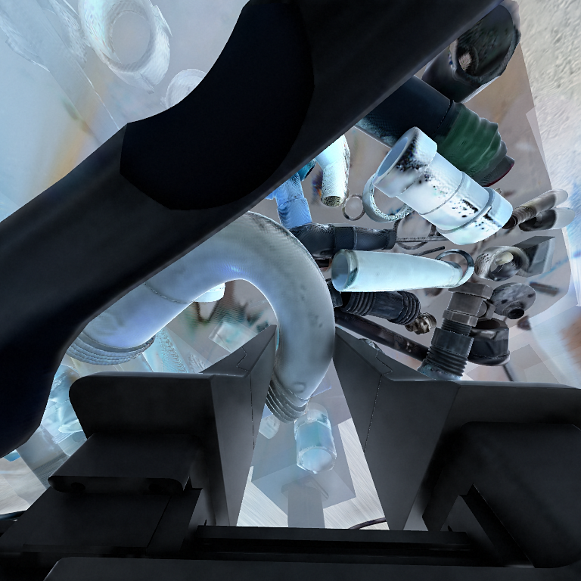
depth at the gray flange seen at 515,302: 7.0 in
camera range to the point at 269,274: 2.9 in
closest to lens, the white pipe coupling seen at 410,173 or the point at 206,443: The point at 206,443
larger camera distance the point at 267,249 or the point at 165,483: The point at 267,249
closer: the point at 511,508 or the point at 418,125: The point at 511,508
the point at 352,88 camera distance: 0.5 in
